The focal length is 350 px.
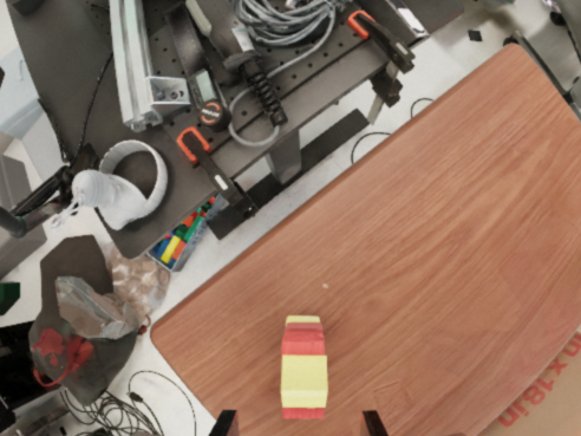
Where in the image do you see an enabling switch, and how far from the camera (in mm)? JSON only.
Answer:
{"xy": [224, 33], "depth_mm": 379}

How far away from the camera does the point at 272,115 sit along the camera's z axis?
0.376m

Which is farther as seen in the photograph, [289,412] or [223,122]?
[223,122]

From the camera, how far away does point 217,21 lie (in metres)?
0.381

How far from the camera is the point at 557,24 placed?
0.639 meters

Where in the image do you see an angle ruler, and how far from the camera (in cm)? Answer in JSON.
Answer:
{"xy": [193, 58], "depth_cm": 40.7}

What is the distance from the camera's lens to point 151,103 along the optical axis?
0.367m

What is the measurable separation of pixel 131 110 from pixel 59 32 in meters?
0.284

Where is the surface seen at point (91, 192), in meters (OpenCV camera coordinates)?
(-0.193, -0.024, 0.303)

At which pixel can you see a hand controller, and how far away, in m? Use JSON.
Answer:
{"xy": [116, 196], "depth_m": 0.350}

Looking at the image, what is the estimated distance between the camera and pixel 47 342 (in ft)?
2.607

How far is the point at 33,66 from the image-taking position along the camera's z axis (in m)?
0.441

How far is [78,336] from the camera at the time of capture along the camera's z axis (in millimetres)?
864

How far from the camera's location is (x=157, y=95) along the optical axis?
0.383 meters

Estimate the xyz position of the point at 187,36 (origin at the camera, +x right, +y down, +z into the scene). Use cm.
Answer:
(-13.9, -24.0, 41.0)

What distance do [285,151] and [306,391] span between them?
0.630 metres

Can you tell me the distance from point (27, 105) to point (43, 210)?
1.099 meters

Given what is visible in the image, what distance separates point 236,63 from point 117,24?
19.0 centimetres

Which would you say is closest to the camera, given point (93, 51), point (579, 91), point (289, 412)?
point (289, 412)

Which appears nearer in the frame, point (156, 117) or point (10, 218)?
point (10, 218)
